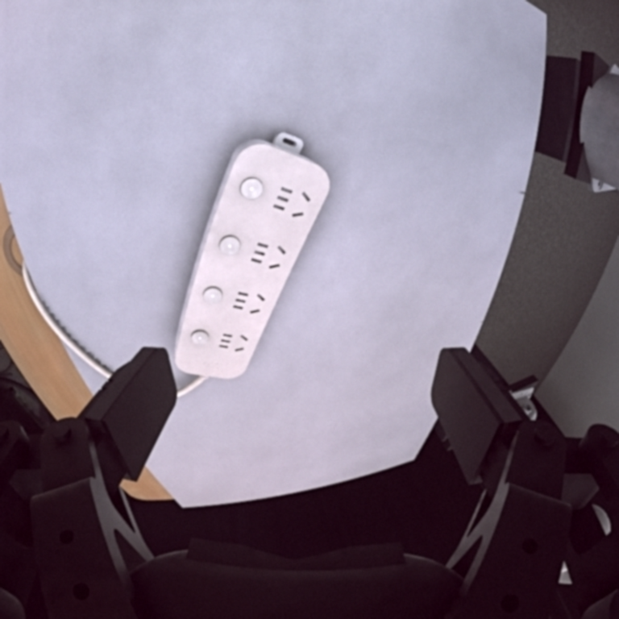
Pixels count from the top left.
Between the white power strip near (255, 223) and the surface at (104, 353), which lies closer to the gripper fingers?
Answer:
white power strip near (255, 223)
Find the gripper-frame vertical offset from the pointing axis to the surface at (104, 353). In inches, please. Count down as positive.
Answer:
3.5
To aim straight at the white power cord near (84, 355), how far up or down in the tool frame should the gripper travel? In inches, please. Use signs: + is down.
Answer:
3.4
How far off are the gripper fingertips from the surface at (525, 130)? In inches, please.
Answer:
13.0
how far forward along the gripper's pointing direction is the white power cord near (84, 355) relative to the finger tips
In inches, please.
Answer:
5.2
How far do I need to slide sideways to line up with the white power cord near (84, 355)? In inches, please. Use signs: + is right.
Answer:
-8.8
